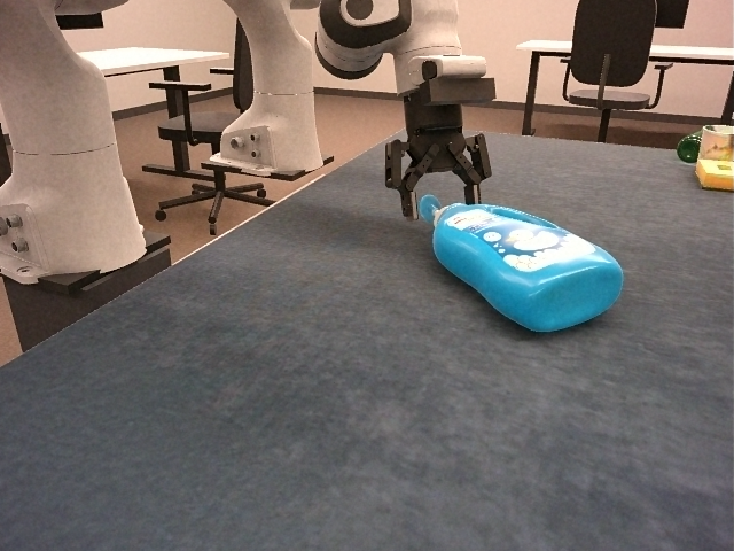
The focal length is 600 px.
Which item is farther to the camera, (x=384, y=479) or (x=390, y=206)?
(x=390, y=206)

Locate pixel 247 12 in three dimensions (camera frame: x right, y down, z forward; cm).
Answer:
(-19.9, -43.6, 98.7)

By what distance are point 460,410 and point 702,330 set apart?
0.302 metres

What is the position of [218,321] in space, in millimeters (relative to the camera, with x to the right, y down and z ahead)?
(-153, 48, 612)

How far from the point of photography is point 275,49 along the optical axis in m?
1.031

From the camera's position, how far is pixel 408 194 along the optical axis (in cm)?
76.5

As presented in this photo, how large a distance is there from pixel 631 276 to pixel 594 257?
0.550 ft

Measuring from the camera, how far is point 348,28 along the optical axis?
2.324ft

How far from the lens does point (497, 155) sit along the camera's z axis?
4.204 feet

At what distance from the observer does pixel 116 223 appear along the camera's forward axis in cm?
71.2

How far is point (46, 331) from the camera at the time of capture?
0.737m

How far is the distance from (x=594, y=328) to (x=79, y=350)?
1.663 feet

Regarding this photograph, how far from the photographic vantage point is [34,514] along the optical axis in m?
0.383

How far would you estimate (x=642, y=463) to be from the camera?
43.5 cm

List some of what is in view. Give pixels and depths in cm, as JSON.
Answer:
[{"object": "yellow sponge", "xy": [719, 170], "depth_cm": 107.8}, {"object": "blue detergent bottle", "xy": [530, 266], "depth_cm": 59.3}]

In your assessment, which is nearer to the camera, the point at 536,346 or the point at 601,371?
the point at 601,371

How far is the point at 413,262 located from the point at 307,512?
0.419 meters

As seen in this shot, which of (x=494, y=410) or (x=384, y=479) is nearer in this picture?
(x=384, y=479)
